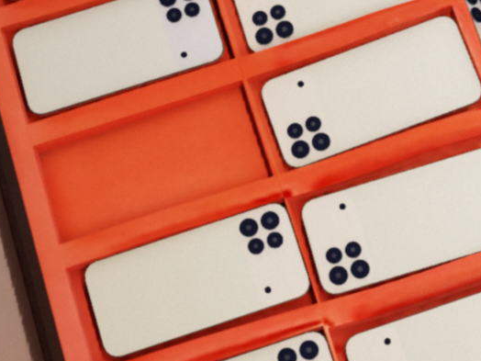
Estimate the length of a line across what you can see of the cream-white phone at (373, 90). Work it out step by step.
Actual size ≈ 16.8 cm
Endpoints: (272, 128), (469, 55)
Size in the image = √((469 − 272)² + (128 − 55)²) = 210 px
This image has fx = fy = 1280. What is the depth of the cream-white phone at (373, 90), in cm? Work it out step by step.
Depth = focal length × actual size / size in the image = 1280 × 16.8 / 210 = 102.4 cm
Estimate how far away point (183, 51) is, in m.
1.045
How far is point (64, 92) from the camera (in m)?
1.043
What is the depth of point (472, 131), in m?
0.996
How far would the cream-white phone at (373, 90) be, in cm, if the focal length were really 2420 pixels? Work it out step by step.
Depth = focal length × actual size / size in the image = 2420 × 16.8 / 210 = 193.6 cm
